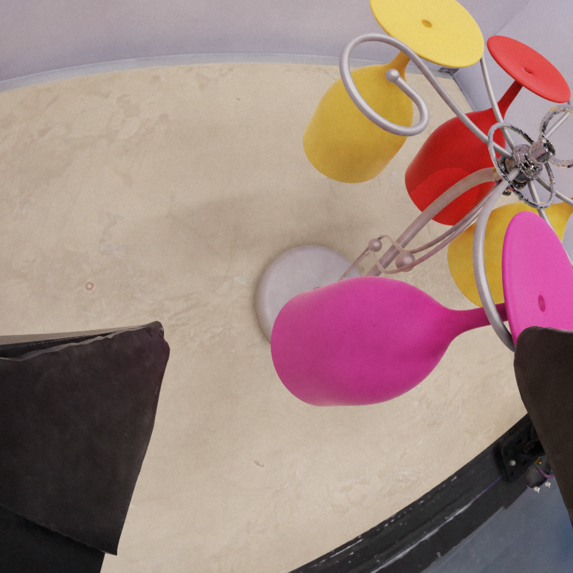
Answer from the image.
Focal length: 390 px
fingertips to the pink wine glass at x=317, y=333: 12 cm
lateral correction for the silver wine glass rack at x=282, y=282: Left
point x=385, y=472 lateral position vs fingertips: Right: 8 cm
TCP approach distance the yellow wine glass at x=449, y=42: 17 cm
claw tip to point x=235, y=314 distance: 36 cm
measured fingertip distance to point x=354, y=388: 12 cm
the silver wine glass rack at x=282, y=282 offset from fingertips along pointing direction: 28 cm
